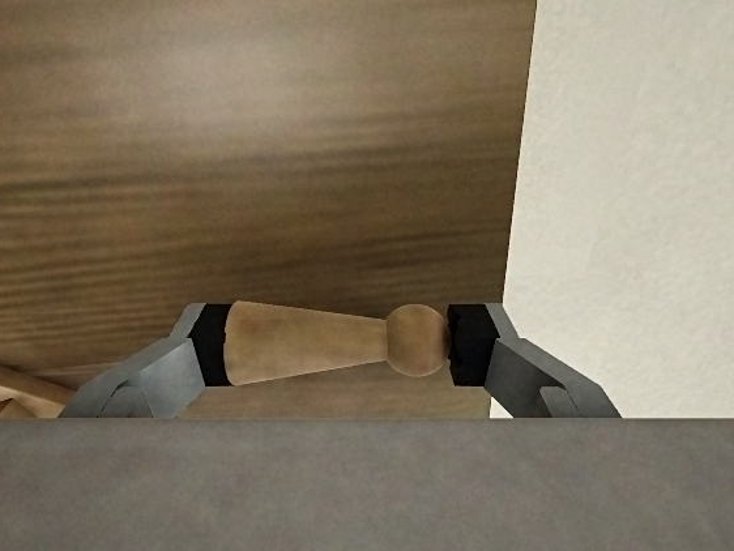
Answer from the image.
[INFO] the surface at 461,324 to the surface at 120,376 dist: 8.2 centimetres
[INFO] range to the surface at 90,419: 6.8 centimetres
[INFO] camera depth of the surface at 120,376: 8.5 centimetres
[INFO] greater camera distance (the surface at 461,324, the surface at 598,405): The surface at 461,324
